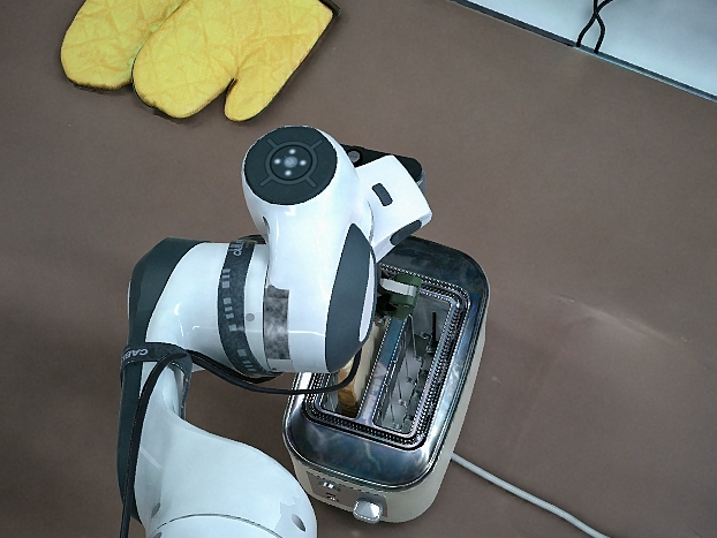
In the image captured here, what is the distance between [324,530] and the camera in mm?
1790

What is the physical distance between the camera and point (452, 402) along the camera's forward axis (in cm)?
164.4

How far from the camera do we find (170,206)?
6.280 feet

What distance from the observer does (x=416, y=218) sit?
1395mm

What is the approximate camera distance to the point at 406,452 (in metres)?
1.626

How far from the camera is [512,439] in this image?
5.953ft

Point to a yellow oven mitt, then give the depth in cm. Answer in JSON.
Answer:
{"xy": [194, 54], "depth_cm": 194.0}

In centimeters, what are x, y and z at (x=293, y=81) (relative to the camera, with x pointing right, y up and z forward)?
(-7.4, 21.3, 195.9)

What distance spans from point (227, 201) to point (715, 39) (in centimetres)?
58.5

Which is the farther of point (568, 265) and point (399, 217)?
point (568, 265)

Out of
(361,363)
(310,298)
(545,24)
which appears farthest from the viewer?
(545,24)

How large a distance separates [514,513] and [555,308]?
8.99 inches

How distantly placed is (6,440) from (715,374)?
0.755 meters

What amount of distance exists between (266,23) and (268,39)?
19 mm

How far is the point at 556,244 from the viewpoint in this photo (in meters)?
1.884

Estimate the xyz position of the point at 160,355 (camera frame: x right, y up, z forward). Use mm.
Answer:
(-140, -61, 1224)

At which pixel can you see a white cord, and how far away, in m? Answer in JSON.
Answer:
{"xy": [491, 478], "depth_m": 1.793}

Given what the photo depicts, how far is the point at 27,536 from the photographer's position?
179.9 centimetres

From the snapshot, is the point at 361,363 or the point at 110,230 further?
the point at 110,230
